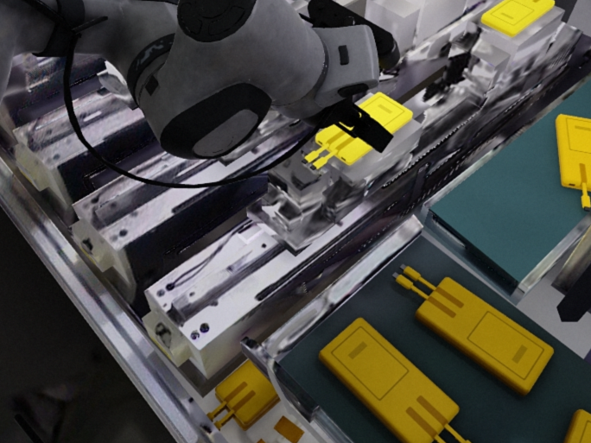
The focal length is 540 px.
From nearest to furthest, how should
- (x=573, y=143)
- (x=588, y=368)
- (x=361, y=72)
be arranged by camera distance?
(x=361, y=72)
(x=588, y=368)
(x=573, y=143)

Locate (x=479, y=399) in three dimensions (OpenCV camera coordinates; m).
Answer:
(0.195, 0.189, 0.562)

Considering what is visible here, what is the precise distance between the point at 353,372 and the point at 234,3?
37.4 cm

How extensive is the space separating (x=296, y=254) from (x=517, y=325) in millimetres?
296

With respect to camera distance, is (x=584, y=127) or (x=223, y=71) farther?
(x=584, y=127)

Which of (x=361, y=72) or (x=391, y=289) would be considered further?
(x=391, y=289)

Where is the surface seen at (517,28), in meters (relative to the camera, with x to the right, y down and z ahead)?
(0.378, -0.329, 0.902)

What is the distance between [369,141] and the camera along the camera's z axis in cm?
63.8

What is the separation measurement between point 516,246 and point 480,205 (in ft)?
0.247

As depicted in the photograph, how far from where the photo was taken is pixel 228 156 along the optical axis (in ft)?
2.738

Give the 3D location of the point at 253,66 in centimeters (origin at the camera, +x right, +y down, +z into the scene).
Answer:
(-3.6, -13.3, 46.3)

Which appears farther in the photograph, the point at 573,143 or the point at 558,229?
the point at 573,143

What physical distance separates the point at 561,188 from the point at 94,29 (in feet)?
2.036

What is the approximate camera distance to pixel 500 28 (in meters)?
0.915

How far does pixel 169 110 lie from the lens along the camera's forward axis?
0.482 metres

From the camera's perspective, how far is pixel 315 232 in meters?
0.744

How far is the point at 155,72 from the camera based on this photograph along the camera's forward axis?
1.618ft

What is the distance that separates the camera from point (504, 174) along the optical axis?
0.755 m

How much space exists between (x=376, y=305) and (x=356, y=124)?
8.53 inches

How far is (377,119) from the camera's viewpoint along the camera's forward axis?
77.4 centimetres

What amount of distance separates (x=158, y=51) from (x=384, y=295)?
0.366 meters

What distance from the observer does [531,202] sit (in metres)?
0.723

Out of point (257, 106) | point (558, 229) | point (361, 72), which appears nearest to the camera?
point (257, 106)
